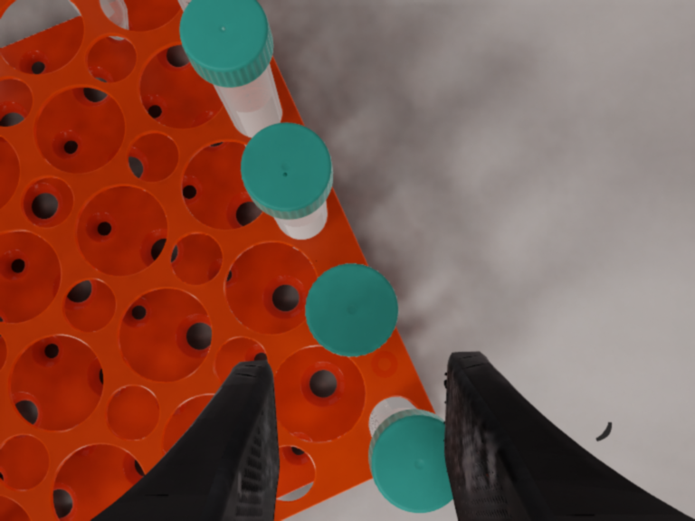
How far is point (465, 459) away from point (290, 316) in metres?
0.16

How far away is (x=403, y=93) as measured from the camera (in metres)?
0.28

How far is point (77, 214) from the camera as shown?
21.5cm

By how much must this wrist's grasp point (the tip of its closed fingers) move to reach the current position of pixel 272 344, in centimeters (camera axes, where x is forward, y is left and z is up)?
(8.8, 2.6, -0.1)

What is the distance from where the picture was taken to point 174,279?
21.3 cm

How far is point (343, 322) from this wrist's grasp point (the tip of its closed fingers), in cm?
3.0

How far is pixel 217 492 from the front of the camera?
0.256 feet

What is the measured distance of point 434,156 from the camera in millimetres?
277

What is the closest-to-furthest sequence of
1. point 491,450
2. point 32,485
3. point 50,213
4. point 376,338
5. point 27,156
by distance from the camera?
point 491,450
point 376,338
point 27,156
point 32,485
point 50,213

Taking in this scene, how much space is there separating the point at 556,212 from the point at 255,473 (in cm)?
20.9

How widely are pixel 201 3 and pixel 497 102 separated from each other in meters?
0.16

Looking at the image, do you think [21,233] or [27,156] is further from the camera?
[21,233]

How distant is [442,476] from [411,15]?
0.671ft

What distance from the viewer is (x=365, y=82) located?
28.1 centimetres

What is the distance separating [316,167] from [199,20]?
4.5cm

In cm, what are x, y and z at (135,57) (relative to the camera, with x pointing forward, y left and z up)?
(27.2, 8.6, 8.2)

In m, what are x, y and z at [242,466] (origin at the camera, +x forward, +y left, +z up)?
(0.089, 0.014, -0.027)

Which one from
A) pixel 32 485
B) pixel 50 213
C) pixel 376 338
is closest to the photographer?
pixel 376 338

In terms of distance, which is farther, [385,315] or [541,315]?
[541,315]

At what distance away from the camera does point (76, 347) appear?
0.845 ft

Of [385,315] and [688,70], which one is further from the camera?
[688,70]

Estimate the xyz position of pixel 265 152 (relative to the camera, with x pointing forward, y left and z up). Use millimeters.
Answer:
(154, 19, 25)

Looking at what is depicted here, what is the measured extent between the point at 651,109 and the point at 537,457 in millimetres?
239

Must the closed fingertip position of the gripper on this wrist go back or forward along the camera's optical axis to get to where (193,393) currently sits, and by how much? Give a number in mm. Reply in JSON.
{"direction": "forward", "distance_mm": 86}

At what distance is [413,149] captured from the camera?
0.28 meters

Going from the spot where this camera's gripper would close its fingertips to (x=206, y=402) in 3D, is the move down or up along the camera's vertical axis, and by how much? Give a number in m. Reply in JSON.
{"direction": "down", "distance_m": 0.029}

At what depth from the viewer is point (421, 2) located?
0.28 meters
